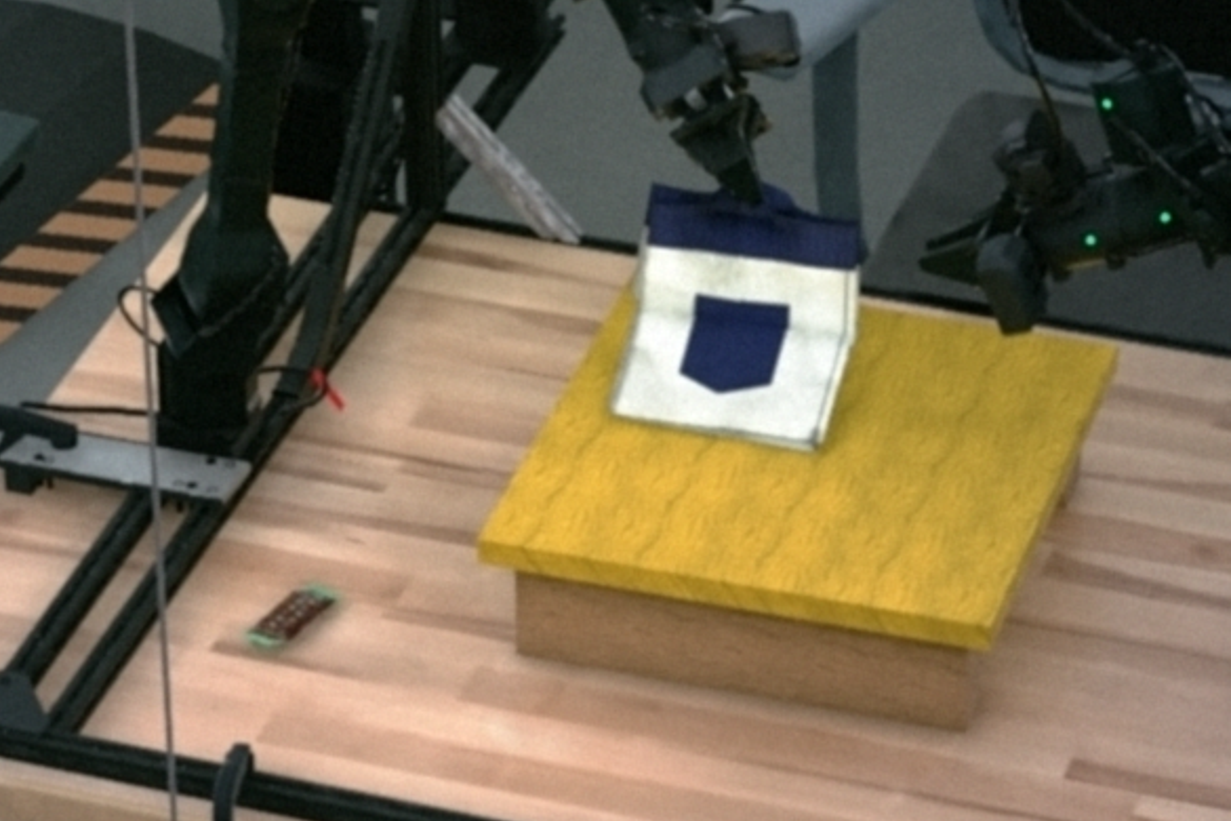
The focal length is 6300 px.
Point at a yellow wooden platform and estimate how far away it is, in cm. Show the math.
Pixel: (800, 586)
Opposite edges: (530, 449), (1039, 539)
Size in the image = sqrt((1039 - 530)^2 + (539 - 449)^2) = 517 px
Real size: about 36.3 cm
Distance = focal length * real size / size in the image = 6300 * 36.3 / 517 = 442.3 cm
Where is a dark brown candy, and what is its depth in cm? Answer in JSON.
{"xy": [318, 603], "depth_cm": 439.4}
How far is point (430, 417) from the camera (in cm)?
461.4
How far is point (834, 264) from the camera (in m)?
4.398
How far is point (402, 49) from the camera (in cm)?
469.5
